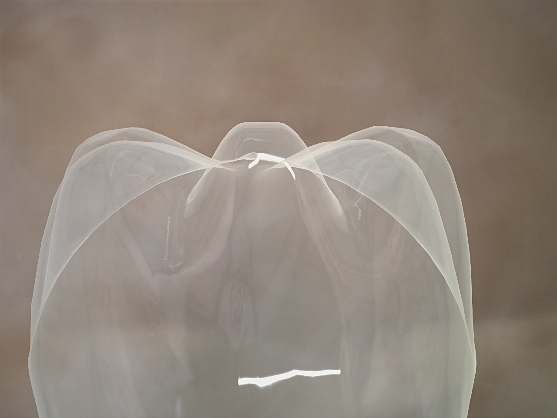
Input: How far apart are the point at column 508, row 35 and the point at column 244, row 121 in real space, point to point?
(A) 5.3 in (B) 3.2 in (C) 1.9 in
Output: C
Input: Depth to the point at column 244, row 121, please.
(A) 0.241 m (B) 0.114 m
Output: B
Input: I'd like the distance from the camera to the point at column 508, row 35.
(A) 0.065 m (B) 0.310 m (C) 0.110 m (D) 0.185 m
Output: C
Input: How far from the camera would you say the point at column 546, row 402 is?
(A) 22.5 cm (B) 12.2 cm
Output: B
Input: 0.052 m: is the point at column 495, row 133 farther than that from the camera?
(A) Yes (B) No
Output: A
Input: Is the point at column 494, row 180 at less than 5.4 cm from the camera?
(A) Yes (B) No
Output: B
